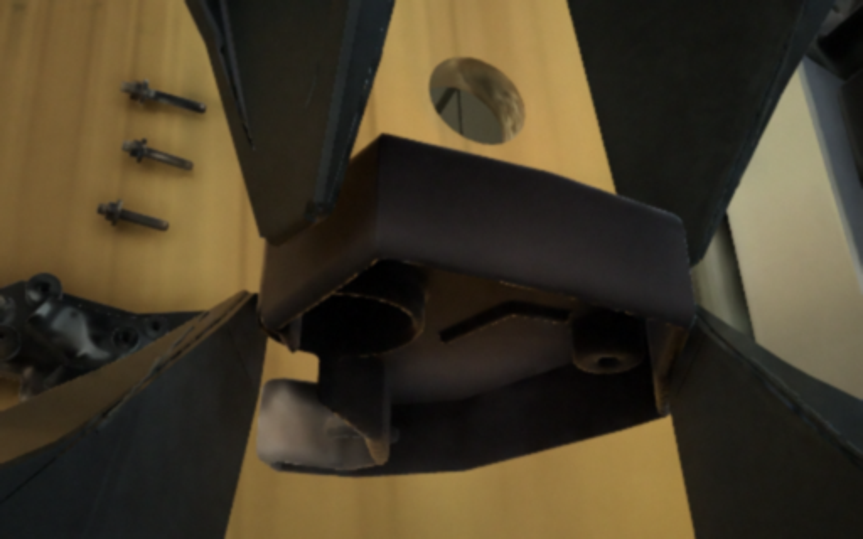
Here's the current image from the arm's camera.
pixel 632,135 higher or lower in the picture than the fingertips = Higher.
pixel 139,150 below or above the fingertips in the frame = Above.
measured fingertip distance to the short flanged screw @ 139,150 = 22.6 centimeters.
